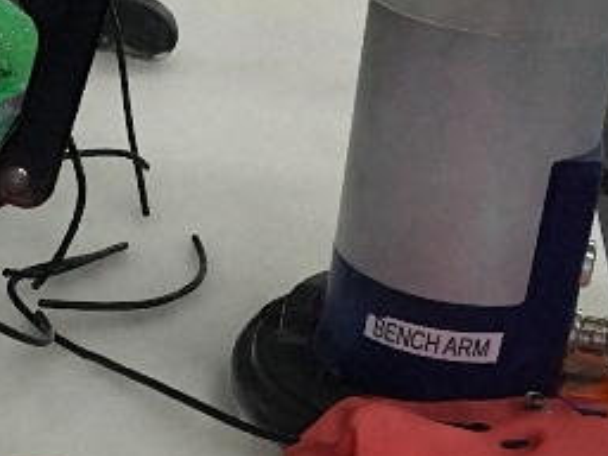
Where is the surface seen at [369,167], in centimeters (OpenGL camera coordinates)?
(2.4, 2.2, -62.9)

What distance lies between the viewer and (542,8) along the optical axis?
0.586m

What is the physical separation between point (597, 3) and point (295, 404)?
18.3cm

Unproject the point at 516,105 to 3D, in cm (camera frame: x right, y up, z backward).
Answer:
(7.3, 4.2, -59.8)

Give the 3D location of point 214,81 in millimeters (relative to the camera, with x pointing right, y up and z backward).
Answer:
(-57, 93, -1078)

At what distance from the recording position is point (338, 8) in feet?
4.231

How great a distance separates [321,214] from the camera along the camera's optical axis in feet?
2.876

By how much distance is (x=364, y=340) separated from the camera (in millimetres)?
646

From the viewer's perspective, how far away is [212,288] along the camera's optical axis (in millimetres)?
773

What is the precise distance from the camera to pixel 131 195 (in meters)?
0.872

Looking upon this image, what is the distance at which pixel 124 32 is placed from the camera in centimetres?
109.1

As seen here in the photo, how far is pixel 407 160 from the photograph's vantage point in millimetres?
615

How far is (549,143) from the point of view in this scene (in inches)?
23.96

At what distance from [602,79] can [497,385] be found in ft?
0.394

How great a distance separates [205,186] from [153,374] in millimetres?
228
